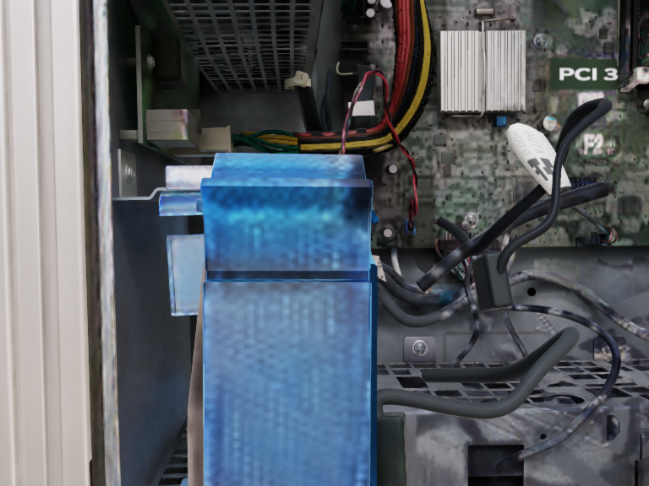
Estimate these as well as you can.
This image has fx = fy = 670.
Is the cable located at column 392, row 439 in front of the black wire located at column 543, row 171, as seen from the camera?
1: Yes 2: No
1

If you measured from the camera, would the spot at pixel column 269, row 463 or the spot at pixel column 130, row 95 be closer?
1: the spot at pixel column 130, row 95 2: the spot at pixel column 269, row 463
2

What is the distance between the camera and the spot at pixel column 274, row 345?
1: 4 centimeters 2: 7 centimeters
2

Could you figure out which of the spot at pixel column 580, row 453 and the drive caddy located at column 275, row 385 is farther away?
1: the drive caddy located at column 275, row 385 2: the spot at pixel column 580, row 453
2

